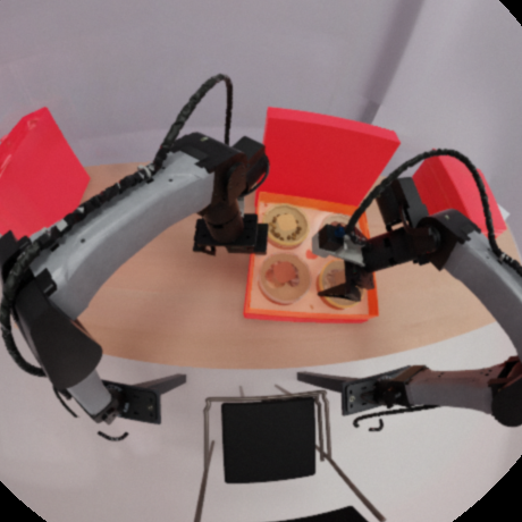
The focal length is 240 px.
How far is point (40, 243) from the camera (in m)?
0.114
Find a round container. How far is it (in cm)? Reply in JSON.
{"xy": [287, 277], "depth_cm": 48.1}
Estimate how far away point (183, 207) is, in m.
0.219
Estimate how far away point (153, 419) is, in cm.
37.9
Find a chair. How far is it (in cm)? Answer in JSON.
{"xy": [277, 443], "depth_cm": 62.8}
